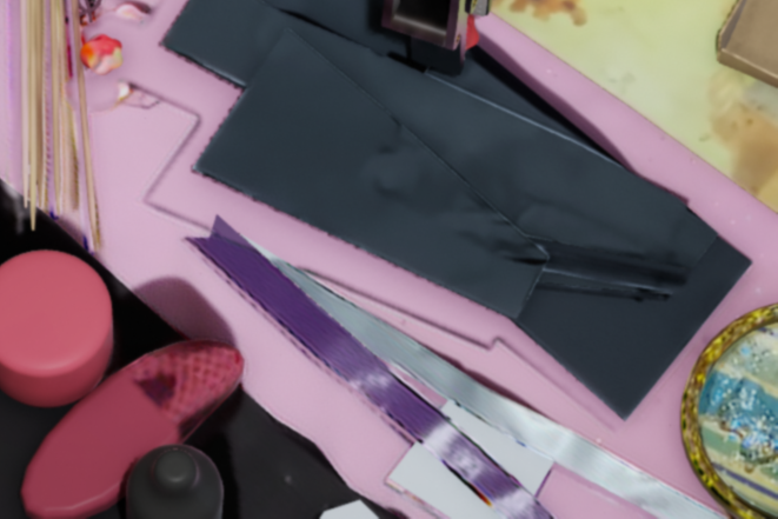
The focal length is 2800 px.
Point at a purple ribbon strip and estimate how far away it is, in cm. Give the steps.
Location: (379, 380)
Edges: (359, 391), (383, 363)
Size in the image = sqrt((383 - 359)^2 + (391 - 363)^2) = 37 px
Actual size: about 1.7 cm
Distance = focal length * actual size / size in the image = 2800 * 1.7 / 37 = 128.6 cm
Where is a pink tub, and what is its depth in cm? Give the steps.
Location: (27, 321)
Edges: (39, 250), (50, 408)
Size in the image = sqrt((50 - 39)^2 + (408 - 250)^2) = 158 px
Actual size: about 7.0 cm
Distance = focal length * actual size / size in the image = 2800 * 7.0 / 158 = 124.1 cm
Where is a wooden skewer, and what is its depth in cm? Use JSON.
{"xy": [39, 134], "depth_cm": 128.6}
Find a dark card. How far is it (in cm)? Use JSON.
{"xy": [213, 24], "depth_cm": 128.8}
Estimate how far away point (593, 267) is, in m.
1.27
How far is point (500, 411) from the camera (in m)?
1.25
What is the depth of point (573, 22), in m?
1.32
